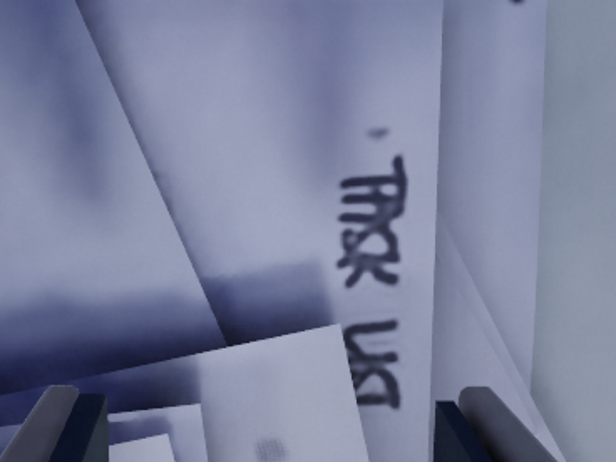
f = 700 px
Input: Where along the depth axis is the spot at pixel column 410, row 131, counting from the camera? Answer in millimetres.
Output: 133mm.
Input: Let me know the depth of the spot at pixel column 141, row 193. Answer in millimetres.
Output: 126mm.
Input: depth from camera for the spot at pixel column 561, row 352
Answer in millimetres.
Output: 162mm.
